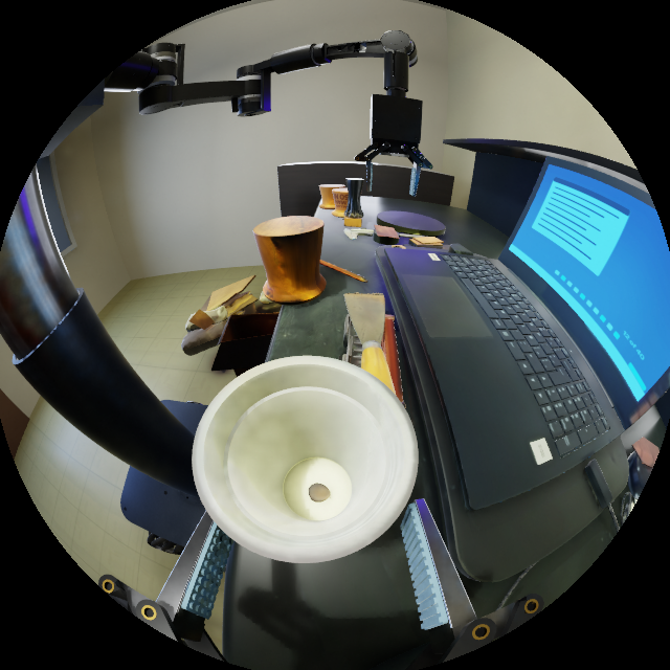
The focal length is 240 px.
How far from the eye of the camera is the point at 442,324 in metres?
0.22

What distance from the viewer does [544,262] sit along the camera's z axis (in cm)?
25.5

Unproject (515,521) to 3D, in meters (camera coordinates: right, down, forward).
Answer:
(0.127, 0.132, 0.095)

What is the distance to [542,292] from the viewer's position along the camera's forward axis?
26.0 cm

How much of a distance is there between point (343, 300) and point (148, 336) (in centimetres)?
171.9

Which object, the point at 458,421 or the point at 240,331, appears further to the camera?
the point at 240,331

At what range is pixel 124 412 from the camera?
0.24m

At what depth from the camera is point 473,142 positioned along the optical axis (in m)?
0.51

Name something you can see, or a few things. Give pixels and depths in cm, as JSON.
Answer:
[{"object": "scraper", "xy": [362, 320], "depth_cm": 23.9}, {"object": "black laptop", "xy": [573, 305], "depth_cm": 20.4}, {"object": "white cup", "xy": [316, 426], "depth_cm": 11.9}, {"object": "round dark turntable", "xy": [404, 221], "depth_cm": 55.8}]

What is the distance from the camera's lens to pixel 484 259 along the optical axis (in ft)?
1.19

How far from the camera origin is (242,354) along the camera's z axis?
0.82 m

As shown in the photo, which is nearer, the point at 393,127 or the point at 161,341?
the point at 393,127

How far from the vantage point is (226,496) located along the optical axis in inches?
2.52

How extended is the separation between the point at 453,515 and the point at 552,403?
139 mm

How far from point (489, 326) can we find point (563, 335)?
134 millimetres

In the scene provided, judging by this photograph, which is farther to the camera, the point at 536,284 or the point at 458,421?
the point at 536,284

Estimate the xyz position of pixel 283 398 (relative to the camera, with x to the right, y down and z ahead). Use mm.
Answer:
(-24, 29, 104)

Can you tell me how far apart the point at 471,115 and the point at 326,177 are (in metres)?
1.05
